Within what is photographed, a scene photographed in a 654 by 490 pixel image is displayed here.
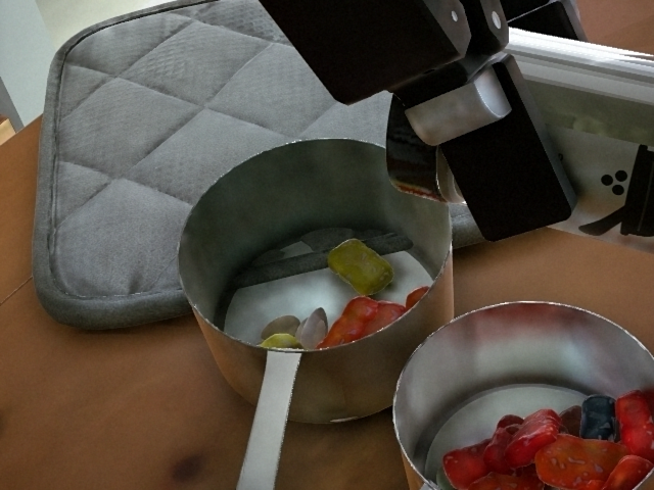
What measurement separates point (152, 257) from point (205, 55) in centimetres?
12.8

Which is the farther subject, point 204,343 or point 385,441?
point 204,343

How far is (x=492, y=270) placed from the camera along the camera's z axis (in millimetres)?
342

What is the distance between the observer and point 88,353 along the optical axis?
1.135ft

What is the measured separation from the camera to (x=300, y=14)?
0.588 ft

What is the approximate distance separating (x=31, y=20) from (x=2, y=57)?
0.273 ft

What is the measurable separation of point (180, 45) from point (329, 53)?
0.290m

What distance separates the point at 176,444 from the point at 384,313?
0.078 m

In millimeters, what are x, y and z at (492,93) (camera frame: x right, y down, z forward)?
(33, -30, 197)

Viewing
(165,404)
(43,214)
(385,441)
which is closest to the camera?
(385,441)

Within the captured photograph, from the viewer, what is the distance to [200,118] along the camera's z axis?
418 millimetres

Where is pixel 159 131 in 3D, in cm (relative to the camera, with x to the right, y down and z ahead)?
(-7.0, -4.8, 41.5)

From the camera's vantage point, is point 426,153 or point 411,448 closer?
point 426,153

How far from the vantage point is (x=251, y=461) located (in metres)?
0.253

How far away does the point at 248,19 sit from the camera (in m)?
0.469

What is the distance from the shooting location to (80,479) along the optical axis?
30.8 centimetres

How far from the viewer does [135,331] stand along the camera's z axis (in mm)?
350
